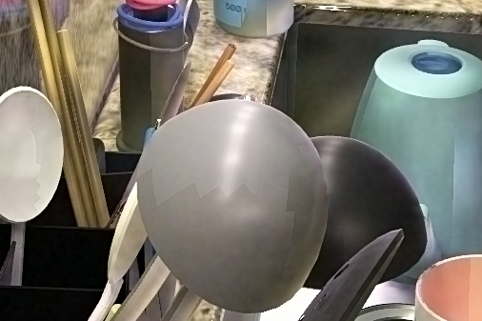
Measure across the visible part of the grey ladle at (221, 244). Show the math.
Physical size ≈ 6.4 cm
Opposite edges: (141, 221), (310, 271)
Size in the image = √((310 − 141)² + (271 − 221)²) = 176 px
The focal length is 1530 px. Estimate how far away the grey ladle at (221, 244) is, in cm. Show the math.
Depth = focal length × physical size ÷ size in the image = 1530 × 6.4 ÷ 176 = 55.6 cm
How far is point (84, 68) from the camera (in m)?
1.084
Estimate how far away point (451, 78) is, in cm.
117.4
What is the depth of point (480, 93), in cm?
116.3
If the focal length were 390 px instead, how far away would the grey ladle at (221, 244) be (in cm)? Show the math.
Depth = focal length × physical size ÷ size in the image = 390 × 6.4 ÷ 176 = 14.2 cm
